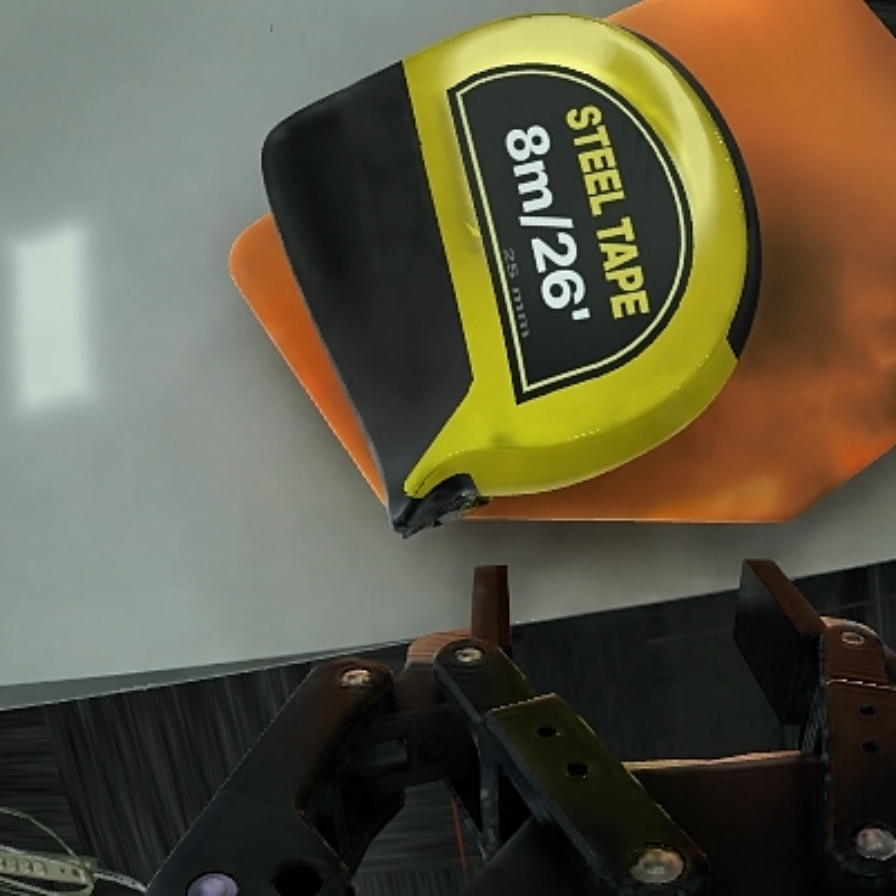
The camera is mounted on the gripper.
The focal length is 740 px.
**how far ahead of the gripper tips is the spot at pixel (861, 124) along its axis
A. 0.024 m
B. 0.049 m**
A

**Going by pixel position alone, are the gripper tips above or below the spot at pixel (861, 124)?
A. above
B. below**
B

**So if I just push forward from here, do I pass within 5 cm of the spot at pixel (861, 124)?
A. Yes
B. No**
B

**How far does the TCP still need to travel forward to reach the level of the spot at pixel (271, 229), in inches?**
0.5 in.

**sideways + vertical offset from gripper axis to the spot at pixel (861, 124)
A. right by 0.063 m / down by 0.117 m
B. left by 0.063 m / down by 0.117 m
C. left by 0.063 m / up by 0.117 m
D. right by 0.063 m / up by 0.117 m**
D

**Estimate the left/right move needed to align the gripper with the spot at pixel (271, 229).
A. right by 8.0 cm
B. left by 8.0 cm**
B

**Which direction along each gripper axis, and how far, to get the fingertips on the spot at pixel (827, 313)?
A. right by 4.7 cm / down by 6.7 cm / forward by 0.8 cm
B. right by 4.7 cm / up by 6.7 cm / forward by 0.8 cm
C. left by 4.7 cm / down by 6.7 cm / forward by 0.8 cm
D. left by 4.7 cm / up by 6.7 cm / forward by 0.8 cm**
B

